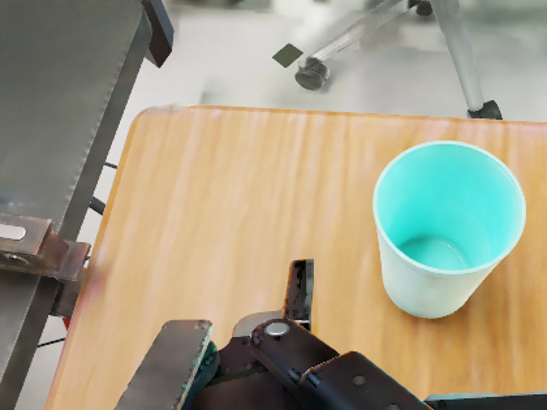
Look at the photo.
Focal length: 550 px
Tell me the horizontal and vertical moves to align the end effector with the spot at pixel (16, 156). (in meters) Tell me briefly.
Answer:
That's 0.195 meters to the left and 0.008 meters up.
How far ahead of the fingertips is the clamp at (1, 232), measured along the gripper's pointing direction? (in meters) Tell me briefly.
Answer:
Looks like 0.045 meters.
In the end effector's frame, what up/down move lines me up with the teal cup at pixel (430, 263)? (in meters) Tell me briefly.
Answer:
It's 0.025 meters down.
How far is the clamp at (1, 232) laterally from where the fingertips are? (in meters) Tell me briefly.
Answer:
0.160 meters to the left, approximately.
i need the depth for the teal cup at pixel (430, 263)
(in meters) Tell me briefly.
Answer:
Roughly 0.239 meters.
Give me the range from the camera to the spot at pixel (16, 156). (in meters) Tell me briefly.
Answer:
0.284 meters or so.
